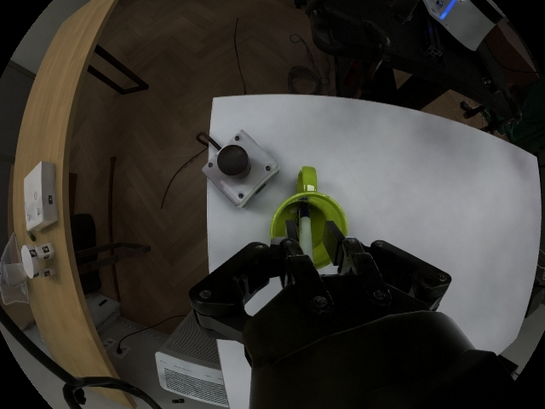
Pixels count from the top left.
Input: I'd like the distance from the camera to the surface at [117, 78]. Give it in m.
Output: 1.073 m.
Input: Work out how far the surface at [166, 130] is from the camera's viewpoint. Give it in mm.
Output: 1054 mm.
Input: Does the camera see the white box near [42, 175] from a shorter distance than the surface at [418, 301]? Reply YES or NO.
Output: NO.
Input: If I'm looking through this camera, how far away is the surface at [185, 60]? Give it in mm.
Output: 1066 mm.
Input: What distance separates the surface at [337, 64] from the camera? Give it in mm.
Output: 959 mm.
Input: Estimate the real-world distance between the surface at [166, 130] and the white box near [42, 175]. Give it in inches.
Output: 32.2 in.
